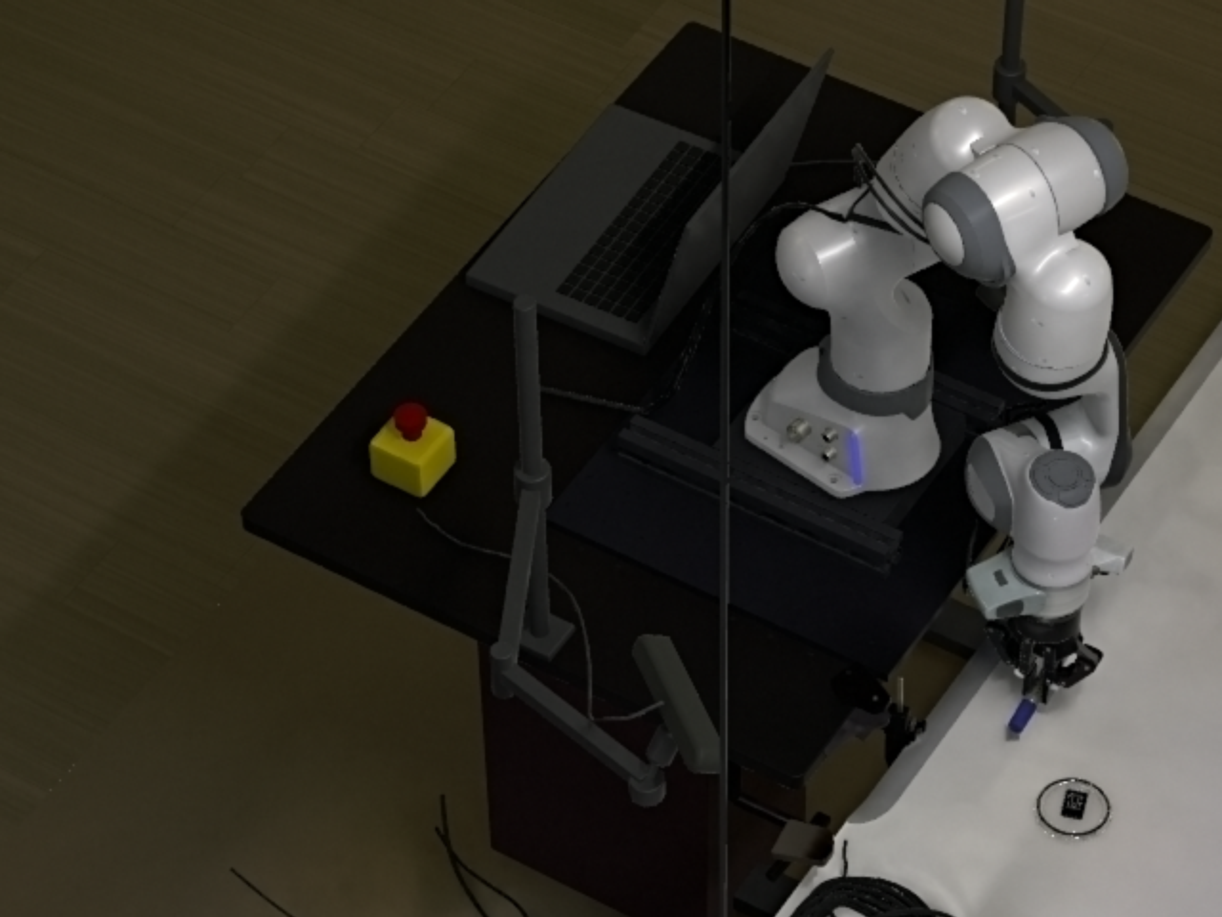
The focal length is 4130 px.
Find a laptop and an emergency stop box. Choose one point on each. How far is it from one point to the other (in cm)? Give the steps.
Laptop: pixel (573, 237), depth ~ 500.5 cm
Emergency stop box: pixel (421, 463), depth ~ 471.2 cm
Difference across the image ~ 33.0 cm
Depth difference = 500.5 - 471.2 = 29.3 cm
Total distance = sqrt(difference across the image**2 + depth difference**2) = sqrt(33.0**2 + 29.3**2) = 44.1 cm
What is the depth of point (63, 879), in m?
5.40
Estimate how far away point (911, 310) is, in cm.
451.5
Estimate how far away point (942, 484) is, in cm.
473.0
